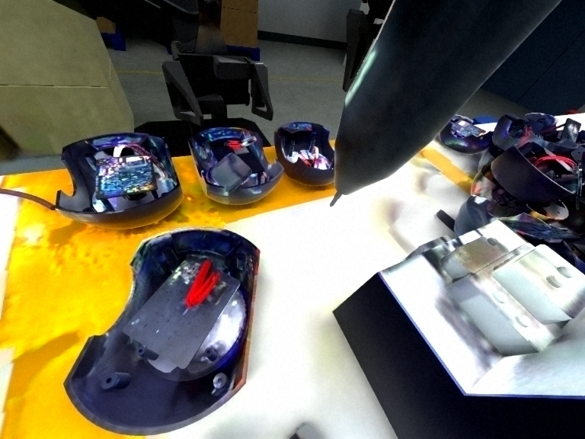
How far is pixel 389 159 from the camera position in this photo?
74 millimetres

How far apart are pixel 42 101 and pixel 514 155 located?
162.8 centimetres

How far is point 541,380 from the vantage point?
0.06 metres

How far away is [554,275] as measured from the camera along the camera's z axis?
88 mm

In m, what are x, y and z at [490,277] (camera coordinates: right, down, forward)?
(0.092, 0.027, 0.095)

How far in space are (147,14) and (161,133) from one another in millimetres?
802

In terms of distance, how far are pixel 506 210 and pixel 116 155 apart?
443 millimetres

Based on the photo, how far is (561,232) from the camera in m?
0.22

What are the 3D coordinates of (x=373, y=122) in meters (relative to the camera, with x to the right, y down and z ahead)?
(0.025, -0.030, 0.064)

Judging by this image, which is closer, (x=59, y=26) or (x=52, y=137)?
(x=59, y=26)

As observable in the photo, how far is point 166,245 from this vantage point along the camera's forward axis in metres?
0.14

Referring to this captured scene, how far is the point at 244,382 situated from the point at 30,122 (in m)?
1.58

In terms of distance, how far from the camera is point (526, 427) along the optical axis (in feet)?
0.20

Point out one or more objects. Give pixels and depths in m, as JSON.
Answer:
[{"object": "dark housing", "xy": [305, 147], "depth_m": 0.296}, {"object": "hanging electric screwdriver", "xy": [391, 126], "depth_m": 0.062}]

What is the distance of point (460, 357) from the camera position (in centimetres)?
8.4

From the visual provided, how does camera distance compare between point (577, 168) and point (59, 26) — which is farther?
point (59, 26)

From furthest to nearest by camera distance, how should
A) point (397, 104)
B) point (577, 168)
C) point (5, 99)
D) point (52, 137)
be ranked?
point (52, 137), point (5, 99), point (577, 168), point (397, 104)

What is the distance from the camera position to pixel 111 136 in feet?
0.62
